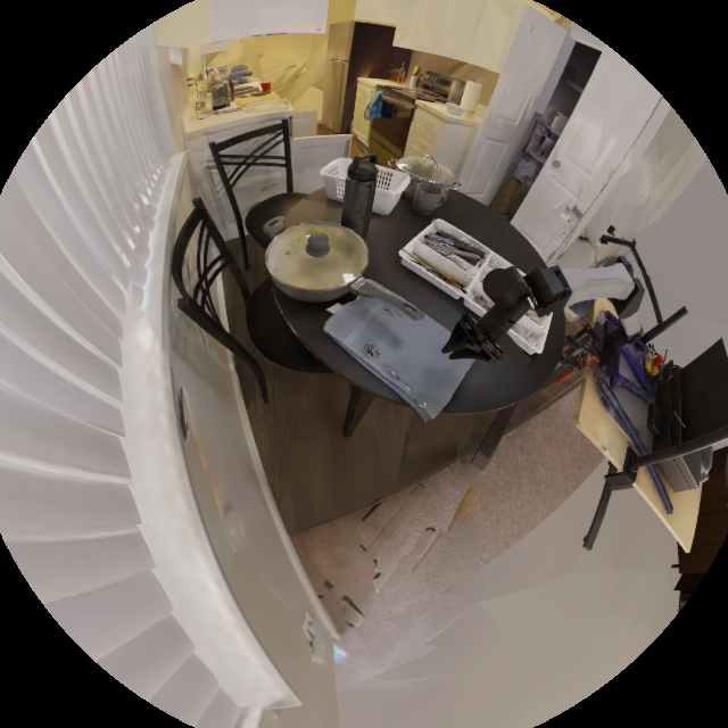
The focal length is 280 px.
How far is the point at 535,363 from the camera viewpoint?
703mm

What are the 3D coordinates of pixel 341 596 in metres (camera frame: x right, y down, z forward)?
(-0.102, 1.072, 0.956)

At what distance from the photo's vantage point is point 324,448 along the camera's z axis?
4.100ft

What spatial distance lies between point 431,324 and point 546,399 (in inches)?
53.30

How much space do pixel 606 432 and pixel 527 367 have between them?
0.335 meters

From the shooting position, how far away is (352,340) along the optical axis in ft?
2.099

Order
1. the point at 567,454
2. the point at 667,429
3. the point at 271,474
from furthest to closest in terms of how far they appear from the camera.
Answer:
the point at 567,454 → the point at 271,474 → the point at 667,429

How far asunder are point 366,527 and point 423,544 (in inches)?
11.56

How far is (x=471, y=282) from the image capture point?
2.417 feet

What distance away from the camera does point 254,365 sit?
894 mm

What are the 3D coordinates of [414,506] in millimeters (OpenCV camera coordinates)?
(241, 679, 1182)

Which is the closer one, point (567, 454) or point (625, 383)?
point (625, 383)

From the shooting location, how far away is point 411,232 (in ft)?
2.826

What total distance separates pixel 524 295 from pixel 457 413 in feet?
1.026

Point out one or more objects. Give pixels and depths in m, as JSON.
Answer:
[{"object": "dark chair", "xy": [287, 355], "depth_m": 0.938}, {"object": "white cutlery rack", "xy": [441, 263], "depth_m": 0.778}, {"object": "blue gray cloth", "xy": [424, 364], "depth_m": 0.637}, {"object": "gray frying pan", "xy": [316, 297], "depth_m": 0.644}]

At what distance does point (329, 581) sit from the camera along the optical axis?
98.4 cm

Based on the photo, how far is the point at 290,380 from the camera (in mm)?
1368
